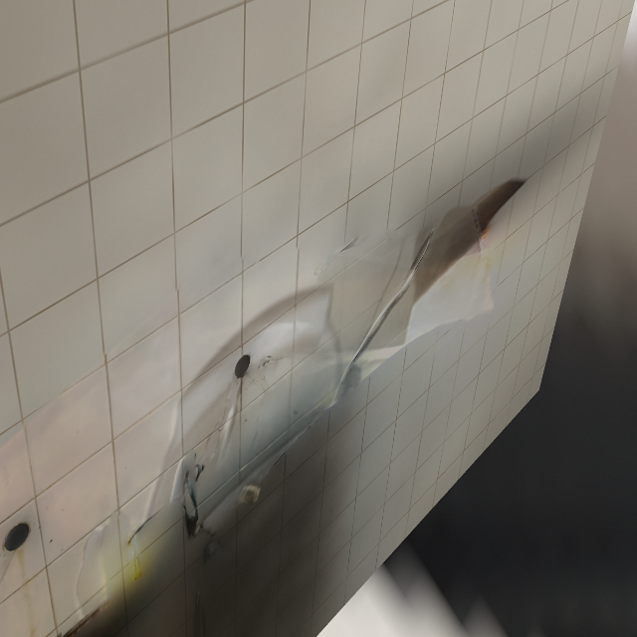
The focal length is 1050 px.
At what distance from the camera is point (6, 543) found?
4.896 ft

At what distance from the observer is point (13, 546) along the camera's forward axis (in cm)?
150.9

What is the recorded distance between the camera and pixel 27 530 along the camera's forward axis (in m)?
1.521

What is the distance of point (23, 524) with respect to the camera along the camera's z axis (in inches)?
59.29

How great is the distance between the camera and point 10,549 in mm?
1506

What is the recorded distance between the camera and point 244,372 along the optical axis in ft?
6.090

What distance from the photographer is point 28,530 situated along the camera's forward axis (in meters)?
1.523
